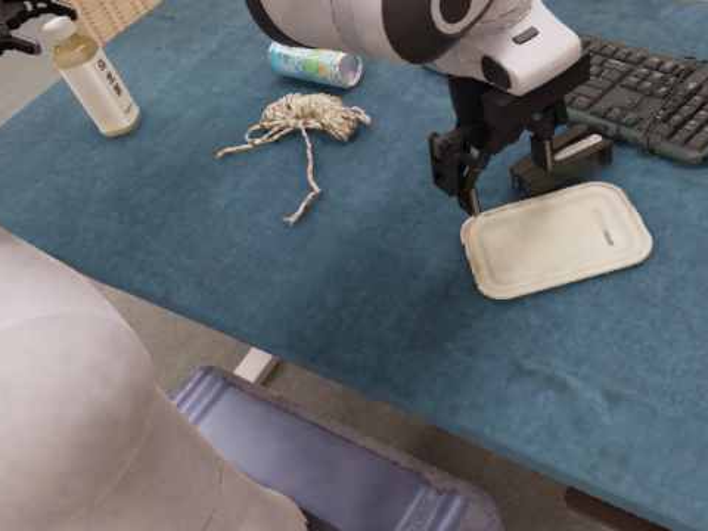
| direct distance the bottle at [109, 99]–the rope at [335, 126] | 39.3 cm. |
| estimated depth of the black stapler at [574, 161] | 71.6 cm. |
| camera proximity the rope at [335, 126] vs the surface at [5, 452] | The surface at [5, 452]. |
| viewer distance to the bottle at [109, 99] | 105.5 cm. |
| the surface at [173, 345] observed depth | 184.0 cm. |
| camera-to-surface at [682, 180] distance | 69.0 cm. |
